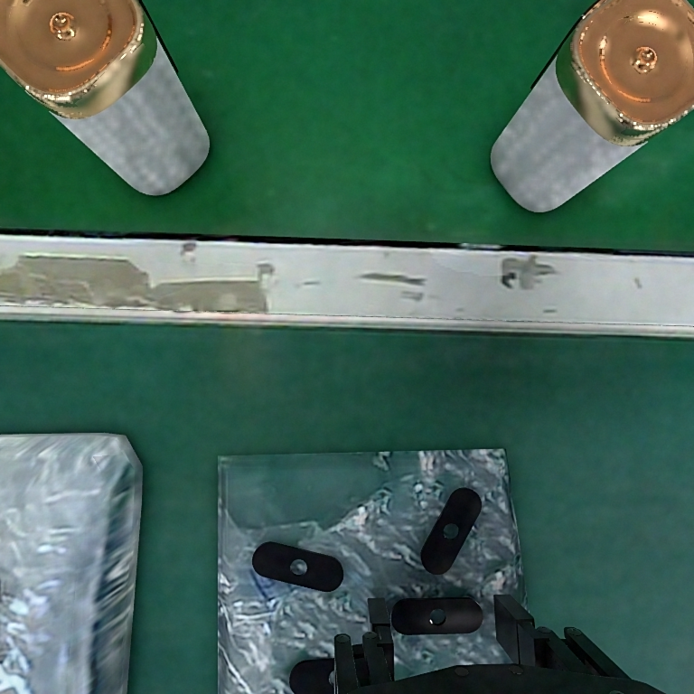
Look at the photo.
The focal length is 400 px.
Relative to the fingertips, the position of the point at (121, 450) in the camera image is higher.
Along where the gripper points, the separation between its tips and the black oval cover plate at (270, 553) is 0.6 in.
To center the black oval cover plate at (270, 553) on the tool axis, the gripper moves 2.9 in left and 0.9 in up.
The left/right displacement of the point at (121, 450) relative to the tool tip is 5.6 in left.
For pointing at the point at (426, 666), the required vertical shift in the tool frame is down.
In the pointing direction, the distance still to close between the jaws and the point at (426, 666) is 0.9 in.
